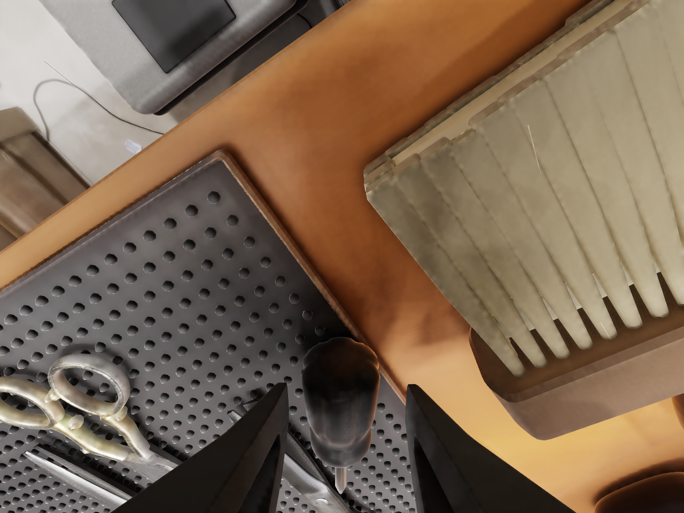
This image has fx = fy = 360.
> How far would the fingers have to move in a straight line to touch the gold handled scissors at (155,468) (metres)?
around 0.104 metres
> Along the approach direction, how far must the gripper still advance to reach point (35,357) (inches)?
around 0.6 inches
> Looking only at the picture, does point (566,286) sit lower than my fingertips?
no
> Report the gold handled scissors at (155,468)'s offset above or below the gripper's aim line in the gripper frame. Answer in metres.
0.059 metres down
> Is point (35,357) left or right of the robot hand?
left
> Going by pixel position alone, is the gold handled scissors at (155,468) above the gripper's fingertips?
no
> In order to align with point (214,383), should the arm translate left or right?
left
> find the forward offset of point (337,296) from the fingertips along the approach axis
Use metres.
around 0.017 metres
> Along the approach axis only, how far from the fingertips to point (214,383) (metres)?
around 0.021 metres
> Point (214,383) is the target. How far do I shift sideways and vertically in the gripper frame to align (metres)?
0.052 metres left, then 0.013 metres down
